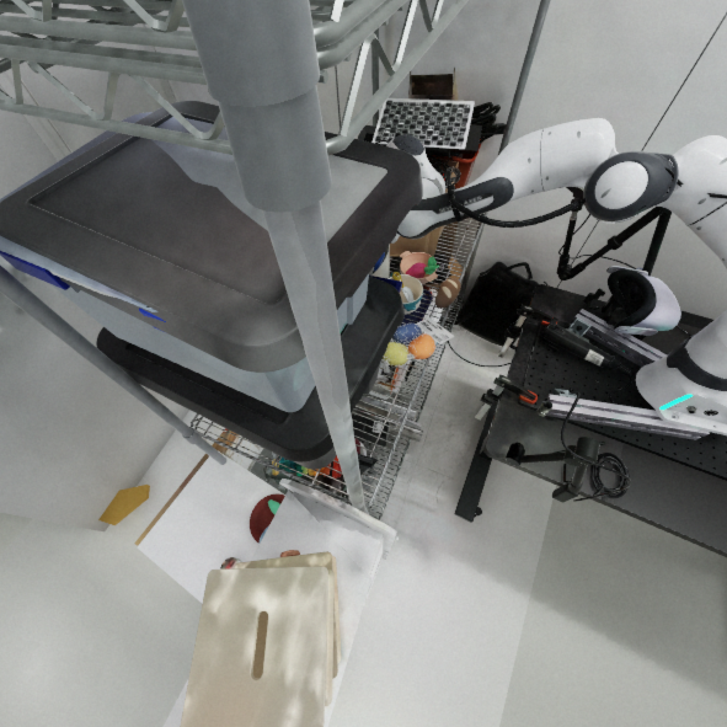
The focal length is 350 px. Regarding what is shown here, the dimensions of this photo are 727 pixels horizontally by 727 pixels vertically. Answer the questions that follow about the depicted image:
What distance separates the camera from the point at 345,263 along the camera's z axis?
1.377 ft

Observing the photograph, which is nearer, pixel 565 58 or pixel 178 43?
pixel 178 43

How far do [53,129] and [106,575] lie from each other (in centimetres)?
158.2

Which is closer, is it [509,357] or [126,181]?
[126,181]

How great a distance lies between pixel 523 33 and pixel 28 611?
271.2 cm

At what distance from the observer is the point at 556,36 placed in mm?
1096

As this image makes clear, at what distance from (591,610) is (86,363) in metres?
2.016

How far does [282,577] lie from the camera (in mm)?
460

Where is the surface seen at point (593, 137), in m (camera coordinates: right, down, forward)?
(0.397, -0.393, 0.630)

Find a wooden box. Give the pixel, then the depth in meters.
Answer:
(236, 694), 0.396 meters

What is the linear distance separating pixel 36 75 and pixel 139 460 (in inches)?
53.68

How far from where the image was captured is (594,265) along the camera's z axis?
162.7cm

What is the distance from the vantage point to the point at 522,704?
1.157 metres

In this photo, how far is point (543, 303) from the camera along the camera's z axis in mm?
1078

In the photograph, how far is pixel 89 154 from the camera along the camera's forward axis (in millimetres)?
562

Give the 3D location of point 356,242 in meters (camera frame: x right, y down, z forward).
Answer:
(-0.011, -0.151, 0.440)

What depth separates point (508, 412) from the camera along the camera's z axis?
35.02 inches

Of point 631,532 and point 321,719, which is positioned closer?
point 321,719

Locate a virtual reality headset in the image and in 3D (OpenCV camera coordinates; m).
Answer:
(643,304), at (0.684, -0.145, 0.884)
